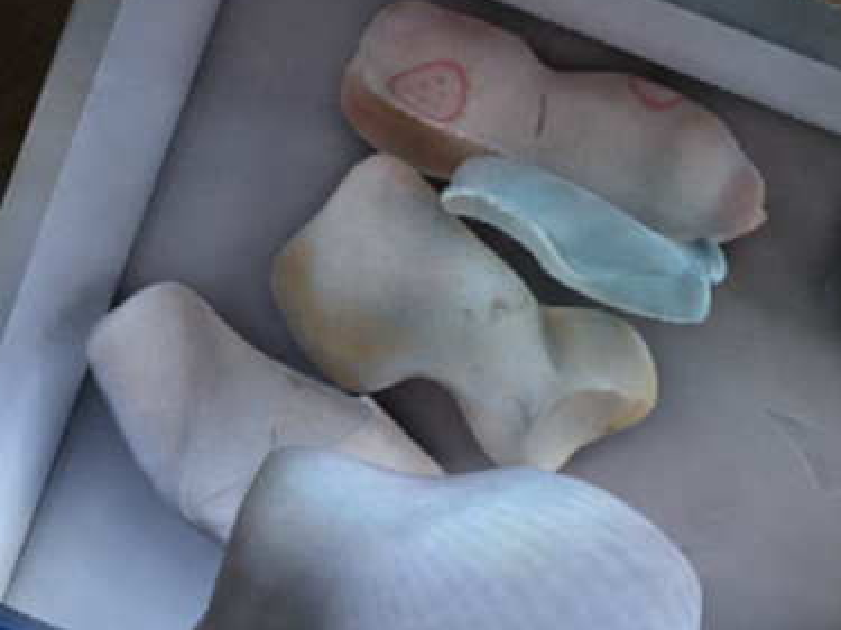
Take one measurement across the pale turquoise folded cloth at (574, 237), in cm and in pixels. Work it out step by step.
True size ≈ 9.2 cm
Edges: (448, 187), (708, 291)
Apparent size = sqrt((708 - 448)^2 + (291 - 187)^2) = 280 px
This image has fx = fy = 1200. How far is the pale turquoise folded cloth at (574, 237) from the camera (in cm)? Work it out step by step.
Distance from the camera = focal length * true size / apparent size = 1200 * 9.2 / 280 = 39.4 cm
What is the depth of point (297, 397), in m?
0.427
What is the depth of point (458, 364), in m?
0.414
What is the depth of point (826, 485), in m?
0.444
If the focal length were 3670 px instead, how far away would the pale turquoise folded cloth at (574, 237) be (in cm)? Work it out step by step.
Distance from the camera = focal length * true size / apparent size = 3670 * 9.2 / 280 = 120.6 cm
